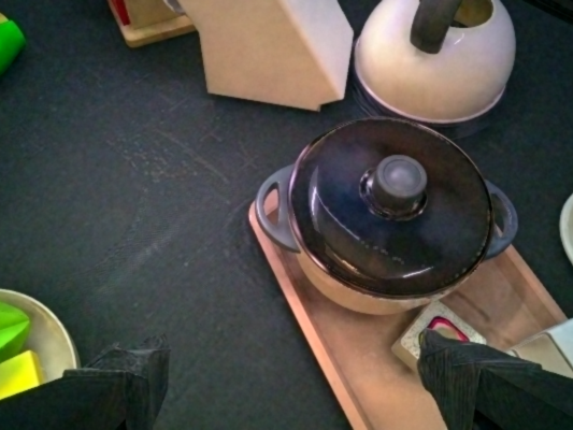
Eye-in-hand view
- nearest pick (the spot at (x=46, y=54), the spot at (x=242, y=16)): the spot at (x=242, y=16)
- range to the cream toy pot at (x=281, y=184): 277 millimetres
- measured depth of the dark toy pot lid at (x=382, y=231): 244 millimetres
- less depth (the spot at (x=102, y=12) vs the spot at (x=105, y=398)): the spot at (x=105, y=398)
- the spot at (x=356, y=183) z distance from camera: 257 millimetres
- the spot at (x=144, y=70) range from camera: 383 millimetres
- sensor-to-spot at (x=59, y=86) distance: 370 millimetres
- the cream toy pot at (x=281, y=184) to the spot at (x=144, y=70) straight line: 187 millimetres
